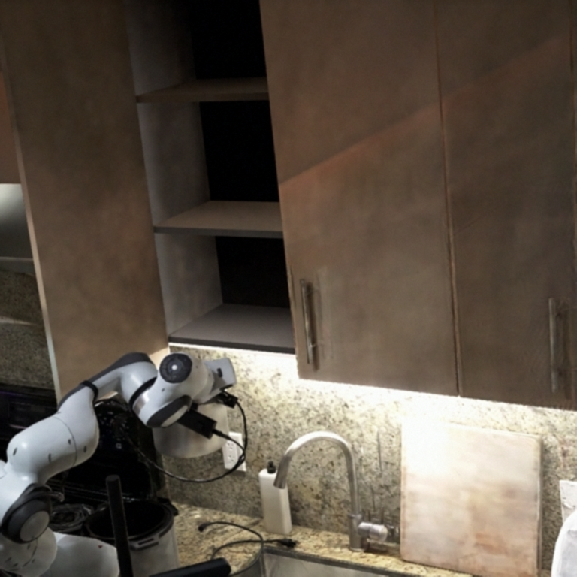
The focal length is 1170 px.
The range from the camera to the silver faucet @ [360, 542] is 10 feet.
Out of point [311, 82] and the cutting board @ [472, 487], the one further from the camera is the cutting board @ [472, 487].
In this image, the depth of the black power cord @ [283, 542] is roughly 10 feet.
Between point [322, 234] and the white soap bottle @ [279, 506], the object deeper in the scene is the white soap bottle @ [279, 506].
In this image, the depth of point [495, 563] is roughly 10 feet.
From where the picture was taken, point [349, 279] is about 9 feet away.
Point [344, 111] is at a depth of 8 feet.
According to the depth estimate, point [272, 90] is 8 feet from the camera.
